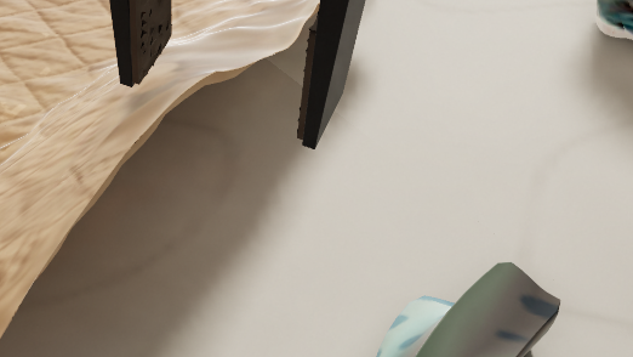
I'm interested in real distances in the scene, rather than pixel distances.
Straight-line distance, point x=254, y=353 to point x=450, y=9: 27.3cm.
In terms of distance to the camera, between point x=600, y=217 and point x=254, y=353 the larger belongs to point x=600, y=217.
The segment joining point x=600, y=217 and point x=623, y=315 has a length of 5.8cm.
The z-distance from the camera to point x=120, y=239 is 46.8cm.
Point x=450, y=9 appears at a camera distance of 63.3cm.
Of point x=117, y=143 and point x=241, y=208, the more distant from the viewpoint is point x=241, y=208.
